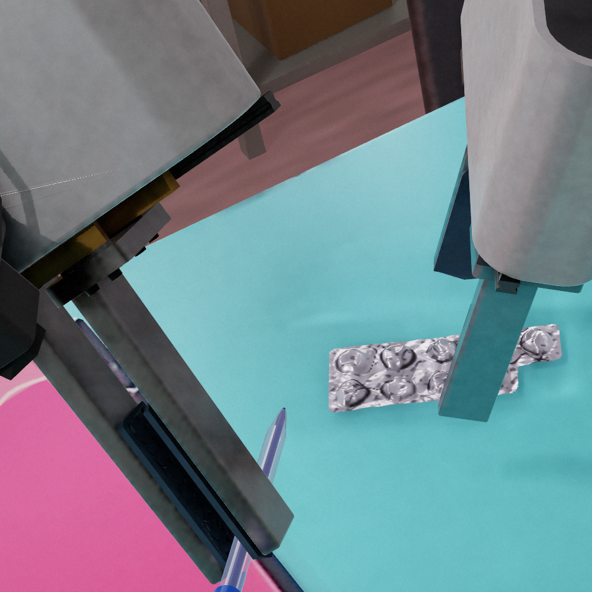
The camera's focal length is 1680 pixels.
the blue pen near (278, 429) depth estimate: 53 centimeters.
the spot at pixel (96, 215) depth estimate: 43 centimeters.
the silver tablet blister strip near (432, 360) depth estimate: 70 centimeters.
the spot at pixel (95, 496) depth estimate: 67 centimeters.
